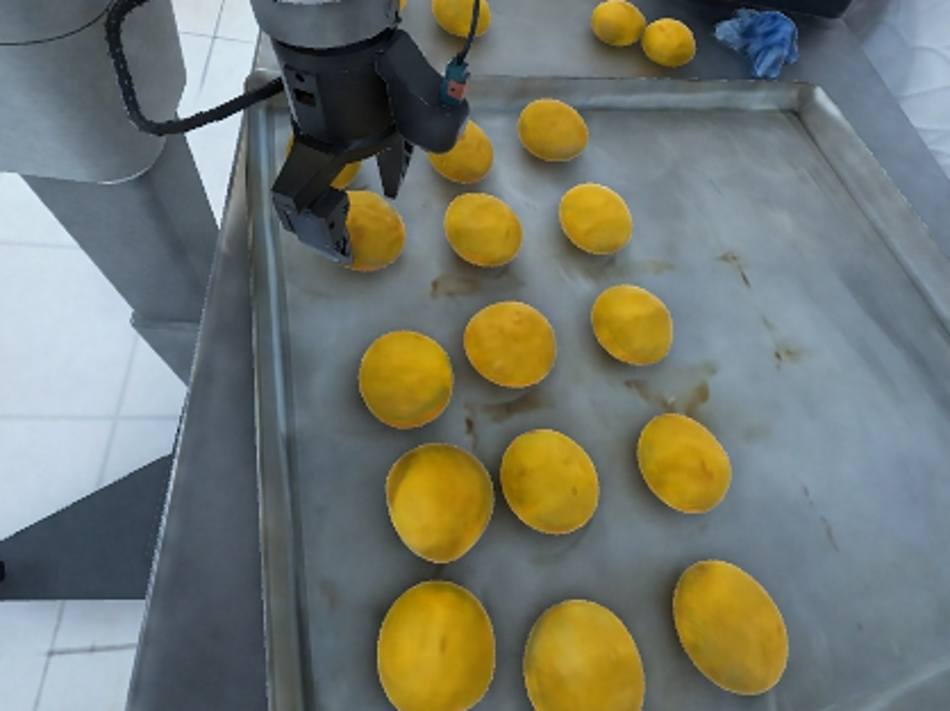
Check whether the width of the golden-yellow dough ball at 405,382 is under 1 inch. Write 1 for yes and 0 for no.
0

